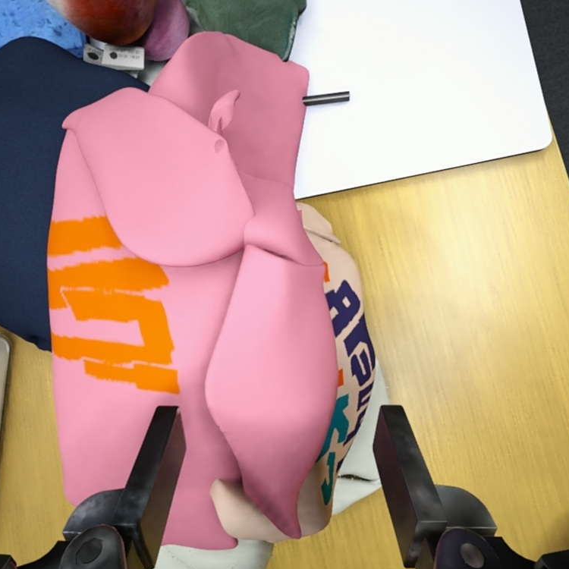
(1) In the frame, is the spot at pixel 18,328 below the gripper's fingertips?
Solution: No.
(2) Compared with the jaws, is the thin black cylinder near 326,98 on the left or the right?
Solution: right
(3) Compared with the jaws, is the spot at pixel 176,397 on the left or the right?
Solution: left
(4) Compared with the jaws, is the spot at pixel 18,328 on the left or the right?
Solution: left
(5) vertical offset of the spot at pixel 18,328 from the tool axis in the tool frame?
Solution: The up/down offset of the spot at pixel 18,328 from the tool axis, in the tool frame, is 51 mm down.
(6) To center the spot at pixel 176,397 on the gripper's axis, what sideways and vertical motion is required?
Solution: The sideways and vertical offset from the gripper's axis to the spot at pixel 176,397 is 42 mm to the left and 13 mm down.
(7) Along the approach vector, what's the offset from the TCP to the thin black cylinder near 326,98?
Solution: 221 mm.
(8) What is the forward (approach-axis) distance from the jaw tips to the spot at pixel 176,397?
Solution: Still 20 mm.
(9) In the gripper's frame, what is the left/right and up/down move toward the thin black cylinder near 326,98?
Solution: It's 38 mm to the right and 95 mm up.
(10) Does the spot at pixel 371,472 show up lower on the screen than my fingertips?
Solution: Yes.
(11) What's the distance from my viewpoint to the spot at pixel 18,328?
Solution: 259 mm, roughly.
